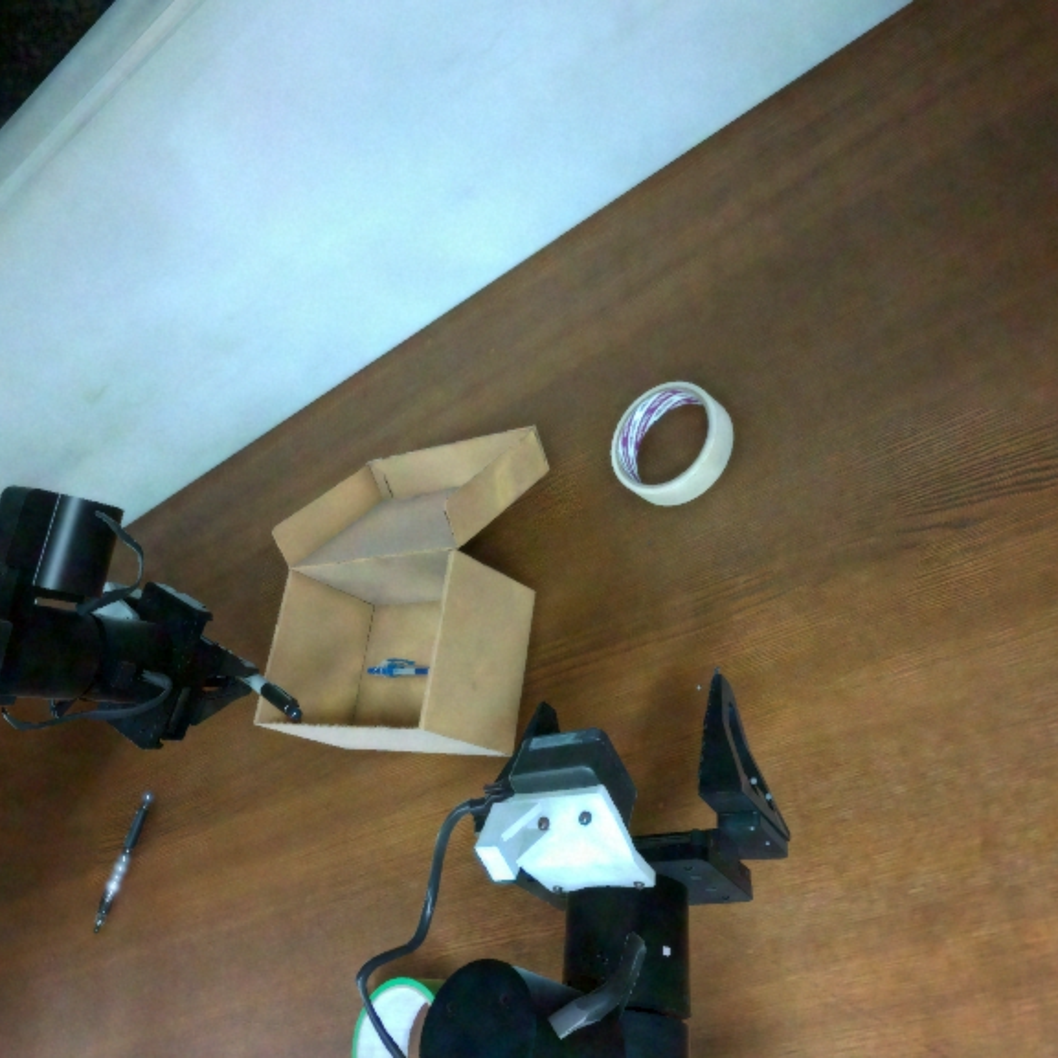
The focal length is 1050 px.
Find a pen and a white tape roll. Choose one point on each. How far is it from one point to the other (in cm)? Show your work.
Pen: at (114, 886), depth: about 106.1 cm
White tape roll: at (627, 432), depth: about 81.0 cm
Offset across the image: about 64.9 cm
Depth offset = 106.1 - 81.0 = 25.1 cm
Straight-line distance = sqrt(offset across the image^2 + depth offset^2) = sqrt(64.9^2 + 25.1^2) = 69.6 cm
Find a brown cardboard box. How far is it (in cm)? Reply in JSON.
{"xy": [370, 533], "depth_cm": 90.0}
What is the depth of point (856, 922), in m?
0.598
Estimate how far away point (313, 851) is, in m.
0.904
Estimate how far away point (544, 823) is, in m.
0.439
